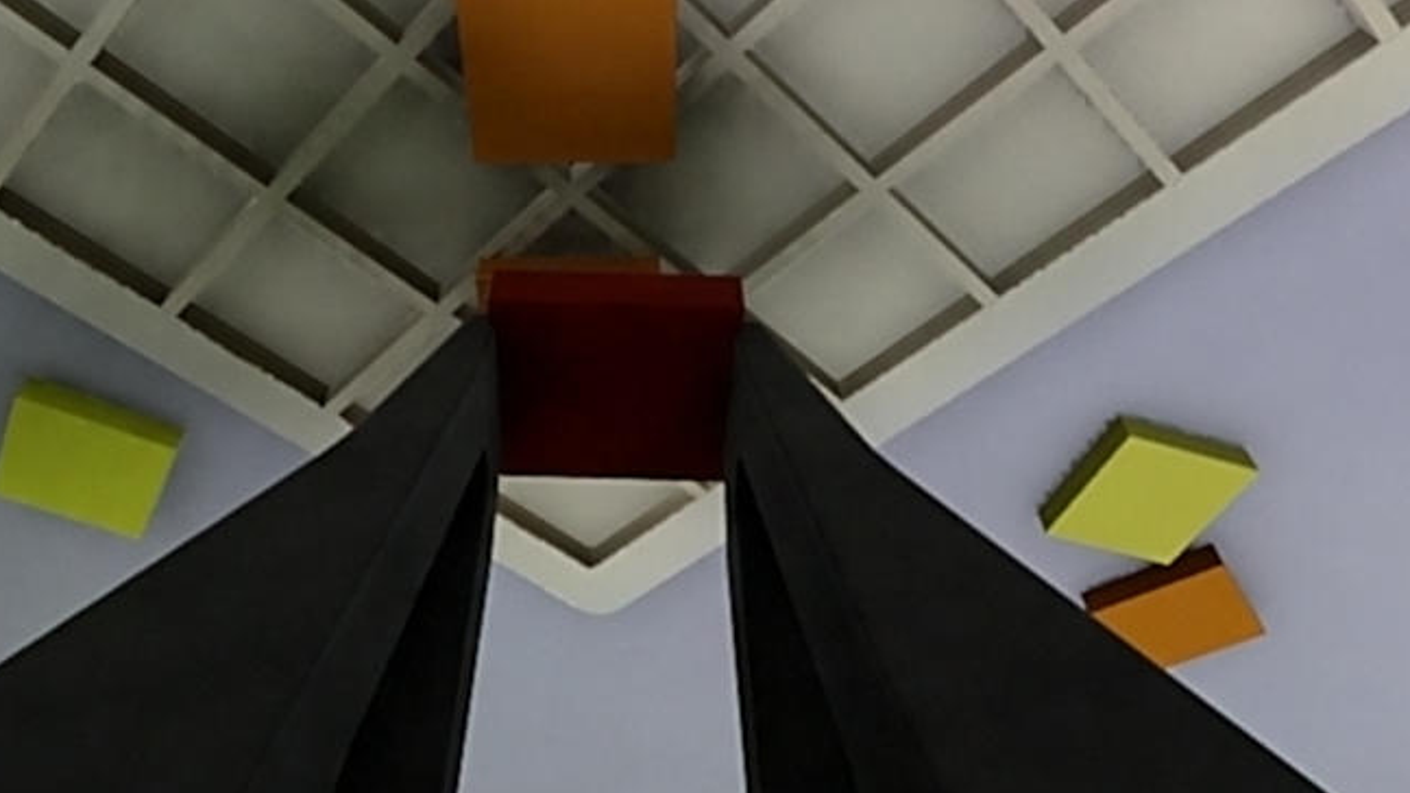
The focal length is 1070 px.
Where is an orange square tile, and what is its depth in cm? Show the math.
Pixel: (545, 27)
Endpoints: (462, 59), (675, 56)
Span in pixels = sqrt((675 - 462)^2 + (59 - 56)^2) = 213 px
Actual span: about 2.6 cm
Distance from the camera = focal length * actual span / span in pixels = 1070 * 2.6 / 213 = 13.1 cm
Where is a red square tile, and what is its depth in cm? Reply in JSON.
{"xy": [569, 349], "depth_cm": 11.0}
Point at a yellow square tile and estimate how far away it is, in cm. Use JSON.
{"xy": [1147, 465], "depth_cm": 17.8}
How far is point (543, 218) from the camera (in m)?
0.149
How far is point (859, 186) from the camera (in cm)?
14.5
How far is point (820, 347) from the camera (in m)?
0.169
